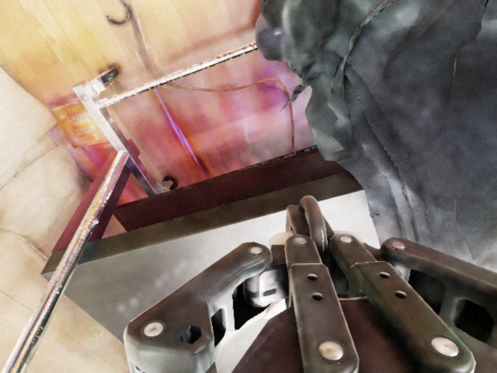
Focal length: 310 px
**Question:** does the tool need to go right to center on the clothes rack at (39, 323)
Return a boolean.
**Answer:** false

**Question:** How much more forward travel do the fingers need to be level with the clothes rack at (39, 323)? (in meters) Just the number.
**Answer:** 0.187

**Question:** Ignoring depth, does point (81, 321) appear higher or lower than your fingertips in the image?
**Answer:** lower

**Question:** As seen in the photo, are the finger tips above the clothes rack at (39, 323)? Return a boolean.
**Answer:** true

